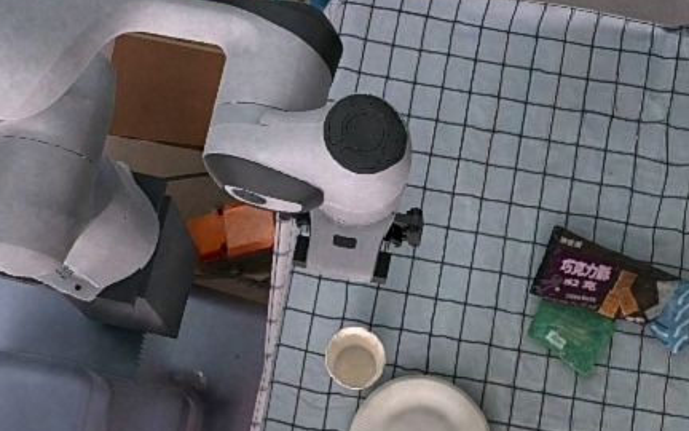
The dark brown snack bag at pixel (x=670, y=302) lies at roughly 1.66 m from the camera.
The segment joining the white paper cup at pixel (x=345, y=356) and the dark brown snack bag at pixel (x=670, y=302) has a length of 0.41 m.
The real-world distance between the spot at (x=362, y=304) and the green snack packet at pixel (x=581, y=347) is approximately 0.28 m.
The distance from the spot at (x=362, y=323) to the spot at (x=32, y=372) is 0.42 m.
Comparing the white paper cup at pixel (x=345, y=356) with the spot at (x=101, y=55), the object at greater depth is the white paper cup at pixel (x=345, y=356).
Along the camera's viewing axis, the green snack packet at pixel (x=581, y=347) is 1.66 m out.
